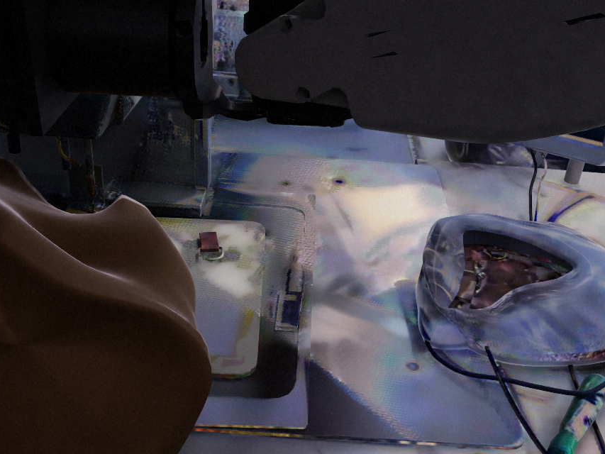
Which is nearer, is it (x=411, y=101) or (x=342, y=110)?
(x=411, y=101)

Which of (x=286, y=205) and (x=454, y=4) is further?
(x=286, y=205)

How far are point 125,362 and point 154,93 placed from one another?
0.175 m

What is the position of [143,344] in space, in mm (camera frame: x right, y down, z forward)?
(-97, 71, 440)

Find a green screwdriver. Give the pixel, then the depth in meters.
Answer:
(573, 428), 0.496 meters

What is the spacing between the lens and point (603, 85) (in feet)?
0.788

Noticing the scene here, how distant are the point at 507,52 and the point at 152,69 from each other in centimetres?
16.0

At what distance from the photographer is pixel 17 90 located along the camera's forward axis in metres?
0.323

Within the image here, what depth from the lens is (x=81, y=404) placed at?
0.429 metres

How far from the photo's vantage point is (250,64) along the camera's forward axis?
0.319 metres

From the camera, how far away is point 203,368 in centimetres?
45.7

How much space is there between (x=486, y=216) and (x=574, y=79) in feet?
1.378

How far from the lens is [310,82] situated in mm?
304

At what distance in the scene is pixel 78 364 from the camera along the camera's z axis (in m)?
0.427

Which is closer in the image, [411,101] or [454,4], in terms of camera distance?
[454,4]

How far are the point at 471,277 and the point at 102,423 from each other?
0.345 meters

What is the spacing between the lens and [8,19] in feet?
1.095

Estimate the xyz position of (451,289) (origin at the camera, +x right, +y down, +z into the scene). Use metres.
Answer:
(0.122, 0.052, 0.595)
